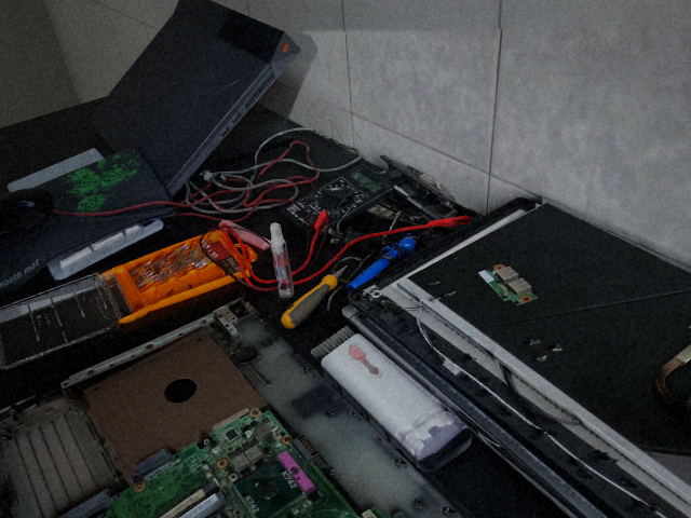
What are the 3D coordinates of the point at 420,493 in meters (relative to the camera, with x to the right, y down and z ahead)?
(0.052, 0.163, 0.417)

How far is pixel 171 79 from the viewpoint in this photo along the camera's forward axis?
882mm

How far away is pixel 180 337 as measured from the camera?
55.3cm

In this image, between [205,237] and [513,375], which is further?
[205,237]

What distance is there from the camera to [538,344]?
45.5 centimetres

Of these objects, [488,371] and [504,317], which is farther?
[504,317]

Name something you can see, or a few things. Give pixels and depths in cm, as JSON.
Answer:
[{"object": "black box", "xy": [207, 78], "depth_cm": 81.8}, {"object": "white cleaning brush", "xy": [376, 384], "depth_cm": 47.9}, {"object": "orange screw bit box", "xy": [176, 272], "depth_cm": 65.0}]

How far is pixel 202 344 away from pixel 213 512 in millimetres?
179

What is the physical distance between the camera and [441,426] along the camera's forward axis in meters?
0.444

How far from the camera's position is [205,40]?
2.878 ft

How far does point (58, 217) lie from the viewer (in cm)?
72.1

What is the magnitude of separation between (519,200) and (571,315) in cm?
18.5

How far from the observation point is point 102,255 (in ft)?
2.212

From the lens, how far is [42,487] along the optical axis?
43.9 centimetres

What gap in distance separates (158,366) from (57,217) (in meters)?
0.296

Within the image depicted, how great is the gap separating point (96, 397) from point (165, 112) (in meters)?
0.464

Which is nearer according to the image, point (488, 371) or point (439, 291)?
point (488, 371)

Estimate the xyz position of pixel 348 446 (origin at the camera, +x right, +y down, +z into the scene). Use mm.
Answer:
(2, 141, 454)
